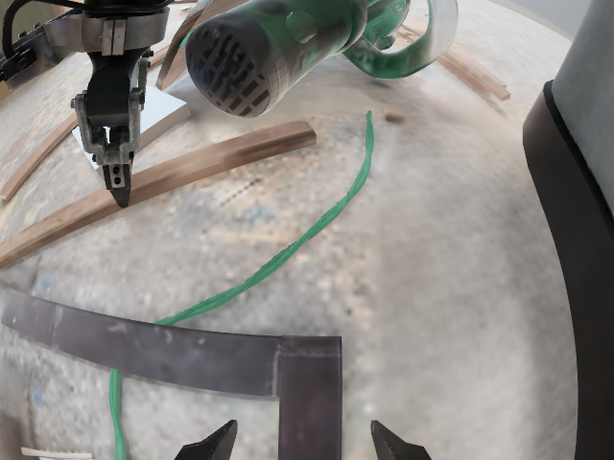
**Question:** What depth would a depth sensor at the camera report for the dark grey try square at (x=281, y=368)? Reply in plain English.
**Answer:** The camera is 139 mm from the dark grey try square at (x=281, y=368).

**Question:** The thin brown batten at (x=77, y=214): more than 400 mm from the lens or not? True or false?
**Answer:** False

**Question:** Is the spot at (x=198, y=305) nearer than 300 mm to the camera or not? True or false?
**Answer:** True

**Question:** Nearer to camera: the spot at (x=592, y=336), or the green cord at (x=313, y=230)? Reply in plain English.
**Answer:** The spot at (x=592, y=336) is nearer the lens.

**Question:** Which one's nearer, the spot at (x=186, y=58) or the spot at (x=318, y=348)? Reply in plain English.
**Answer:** The spot at (x=318, y=348) is in front.

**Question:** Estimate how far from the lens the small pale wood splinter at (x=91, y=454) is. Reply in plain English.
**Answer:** Its depth is about 105 mm.

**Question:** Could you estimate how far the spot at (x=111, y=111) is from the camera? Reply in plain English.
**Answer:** Close to 109 mm.

